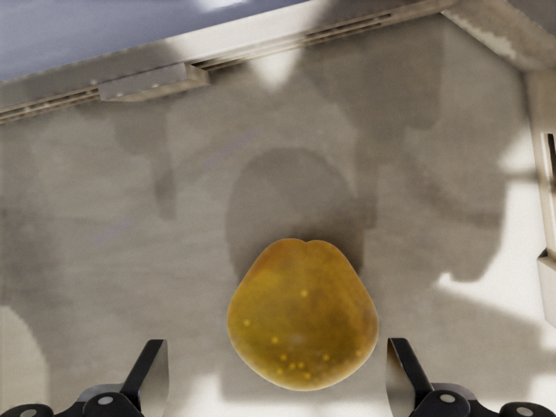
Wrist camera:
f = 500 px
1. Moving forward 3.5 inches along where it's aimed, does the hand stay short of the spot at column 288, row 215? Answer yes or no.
no
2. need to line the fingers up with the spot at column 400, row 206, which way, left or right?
right
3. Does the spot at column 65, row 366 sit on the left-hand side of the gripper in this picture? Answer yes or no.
yes
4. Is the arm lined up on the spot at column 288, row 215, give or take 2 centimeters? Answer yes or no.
no
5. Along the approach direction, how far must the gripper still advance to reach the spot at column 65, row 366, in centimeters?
4.1 centimeters
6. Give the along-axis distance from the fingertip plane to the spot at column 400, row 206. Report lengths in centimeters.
3.7 centimeters
